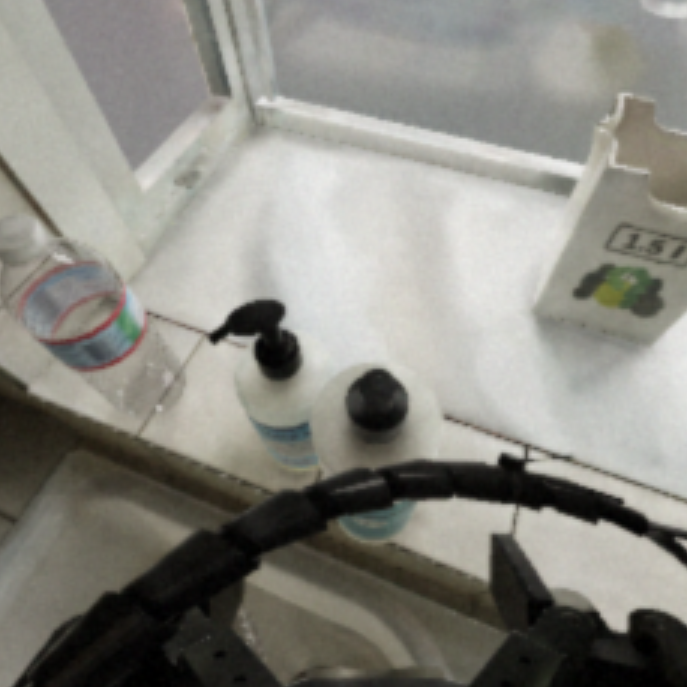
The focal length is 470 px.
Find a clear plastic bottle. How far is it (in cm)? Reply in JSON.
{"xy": [46, 295], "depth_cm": 26.4}
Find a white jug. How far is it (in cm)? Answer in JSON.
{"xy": [637, 289], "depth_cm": 38.1}
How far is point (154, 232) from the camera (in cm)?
50.2
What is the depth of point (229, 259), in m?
0.50
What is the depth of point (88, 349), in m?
0.30
